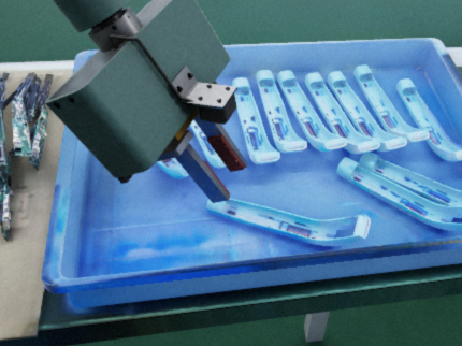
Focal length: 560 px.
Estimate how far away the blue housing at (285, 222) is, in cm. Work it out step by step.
Physical span ≈ 15.6 cm
Opposite edges: (213, 214), (368, 232)
Span in pixels = √((368 − 213)² + (232 − 214)²) = 156 px
Depth = focal length × physical span ÷ span in pixels = 560 × 15.6 ÷ 156 = 56.0 cm
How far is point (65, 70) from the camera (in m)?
0.704
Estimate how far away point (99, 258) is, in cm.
52.3
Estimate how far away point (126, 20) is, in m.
0.409
